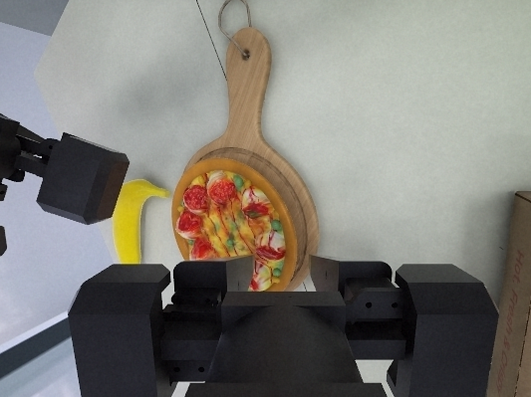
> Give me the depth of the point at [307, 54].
approx. 7.6 inches
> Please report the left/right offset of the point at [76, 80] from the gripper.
left: 12.5 inches
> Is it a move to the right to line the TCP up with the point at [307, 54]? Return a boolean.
true
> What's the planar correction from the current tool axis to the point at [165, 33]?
left: 5.1 inches, up: 8.8 inches
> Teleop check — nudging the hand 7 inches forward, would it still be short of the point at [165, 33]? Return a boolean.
false
